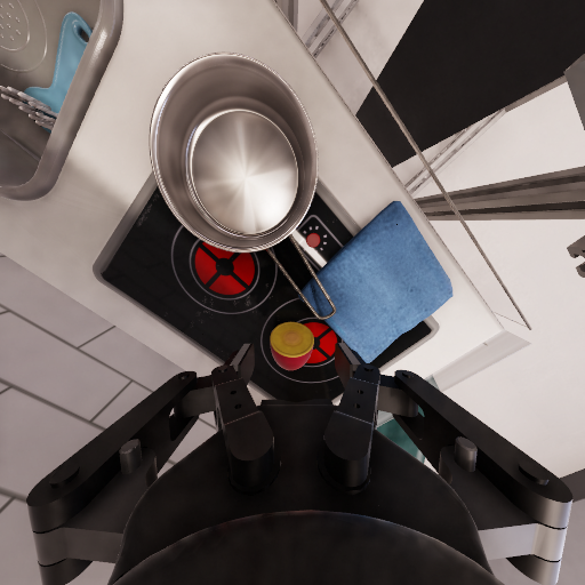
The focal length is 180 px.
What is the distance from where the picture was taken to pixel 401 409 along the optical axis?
0.094 meters

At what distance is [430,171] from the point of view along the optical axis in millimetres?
112

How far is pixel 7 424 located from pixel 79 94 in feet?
0.687

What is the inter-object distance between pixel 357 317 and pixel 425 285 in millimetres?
66

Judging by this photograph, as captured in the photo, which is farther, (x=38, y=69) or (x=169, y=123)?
(x=38, y=69)

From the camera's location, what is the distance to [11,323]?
137mm

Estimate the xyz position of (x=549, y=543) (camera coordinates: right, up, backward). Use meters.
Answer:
(0.063, -0.061, -0.045)

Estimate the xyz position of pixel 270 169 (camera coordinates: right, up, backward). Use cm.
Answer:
(-1.6, 9.0, -13.4)

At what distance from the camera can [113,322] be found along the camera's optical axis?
186 millimetres

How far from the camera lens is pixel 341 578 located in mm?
17

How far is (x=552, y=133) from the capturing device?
56.0 cm

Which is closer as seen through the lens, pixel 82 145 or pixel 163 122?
pixel 163 122

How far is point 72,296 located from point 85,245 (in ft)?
0.188

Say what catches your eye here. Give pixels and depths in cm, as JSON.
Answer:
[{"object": "blue folded cloth", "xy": [371, 311], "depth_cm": 17.1}, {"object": "silver pot", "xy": [261, 129], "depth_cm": 12.6}]

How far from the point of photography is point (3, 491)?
9.5 cm

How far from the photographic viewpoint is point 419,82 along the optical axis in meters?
0.255

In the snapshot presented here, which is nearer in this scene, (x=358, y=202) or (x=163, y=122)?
(x=163, y=122)

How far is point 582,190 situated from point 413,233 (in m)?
0.202
